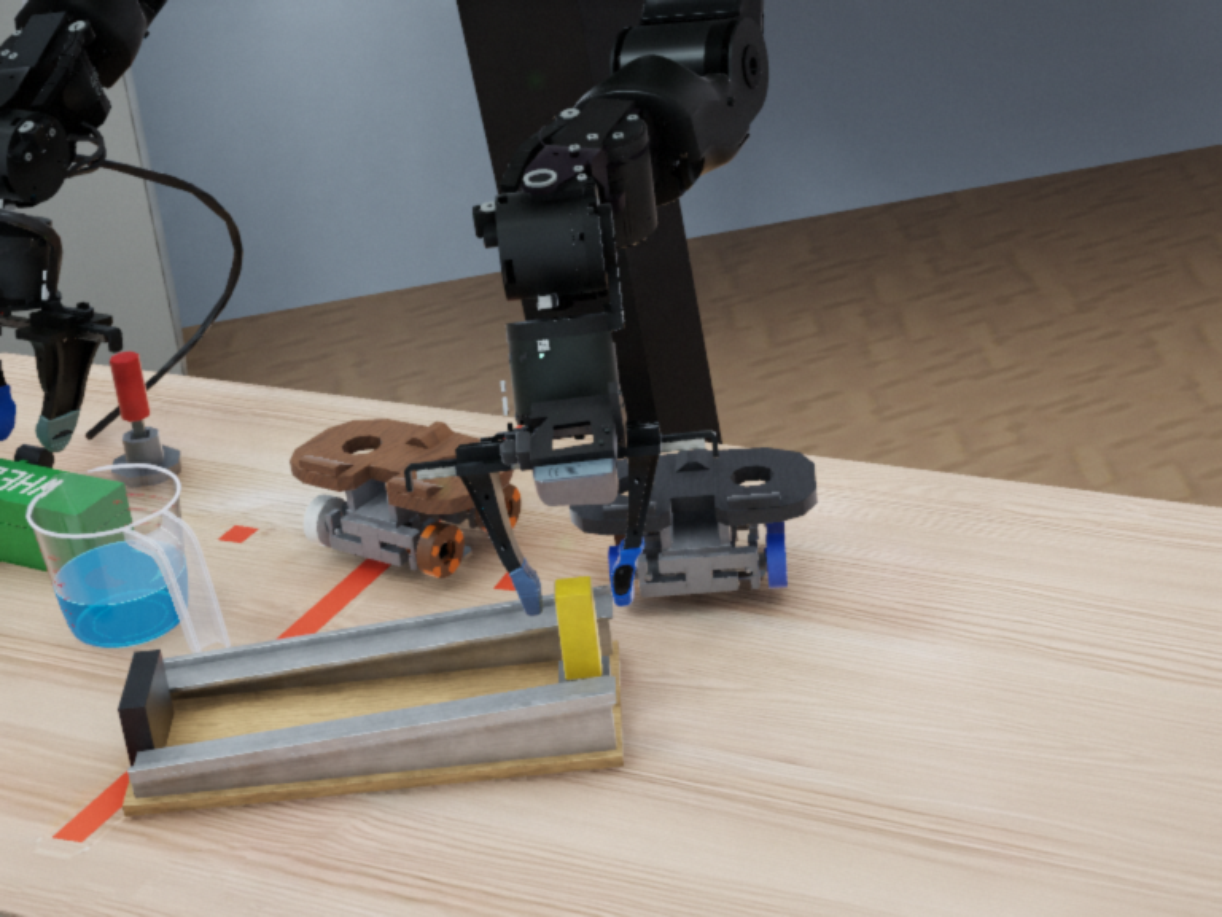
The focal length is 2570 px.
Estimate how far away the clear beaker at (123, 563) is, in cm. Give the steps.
True span ≈ 11.5 cm
Opposite edges: (93, 469), (149, 641)
Span in the image = √((149 - 93)² + (641 - 469)²) = 181 px
Depth = focal length × true span / span in the image = 2570 × 11.5 / 181 = 163.3 cm
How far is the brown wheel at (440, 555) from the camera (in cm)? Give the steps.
True span ≈ 3.4 cm
Opposite edges: (440, 522), (440, 577)
Span in the image = 577 - 522 = 55 px
Depth = focal length × true span / span in the image = 2570 × 3.4 / 55 = 158.9 cm
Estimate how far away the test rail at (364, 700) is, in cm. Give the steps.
True span ≈ 27.0 cm
Opposite edges: (121, 725), (620, 675)
Span in the image = √((620 - 121)² + (725 - 675)²) = 501 px
Depth = focal length × true span / span in the image = 2570 × 27.0 / 501 = 138.5 cm
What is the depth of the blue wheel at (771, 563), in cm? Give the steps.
True span ≈ 3.2 cm
Opposite edges: (770, 533), (773, 588)
Span in the image = √((773 - 770)² + (588 - 533)²) = 55 px
Depth = focal length × true span / span in the image = 2570 × 3.2 / 55 = 149.5 cm
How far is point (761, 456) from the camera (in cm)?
152.9
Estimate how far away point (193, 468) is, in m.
1.749
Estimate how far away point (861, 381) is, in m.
3.511
